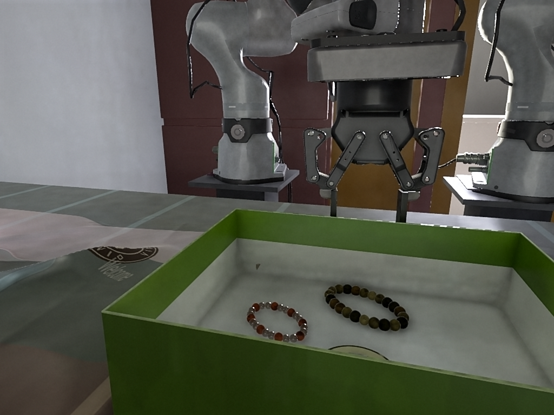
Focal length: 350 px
Along the viewing direction, how far away is the dark bead bracelet at pixel 329,297?
Answer:
Seen from the camera, the dark bead bracelet at pixel 329,297 lies at a depth of 33.0 centimetres.
Is the camera more than 60 centimetres away from the point at 494,271?
Answer:
no
The point at 455,264 and the point at 505,139: how much farther off is the second one?
Answer:
The point at 505,139 is farther from the camera than the point at 455,264 by 36.7 centimetres.
At what distance from the camera does the point at 356,363 appear?
Answer:
The distance between the lens and the point at 356,363 is 15.9 centimetres.
What's the range from the camera to the point at 155,374?
Answer:
The camera sees the point at 155,374 at a depth of 19.3 centimetres.
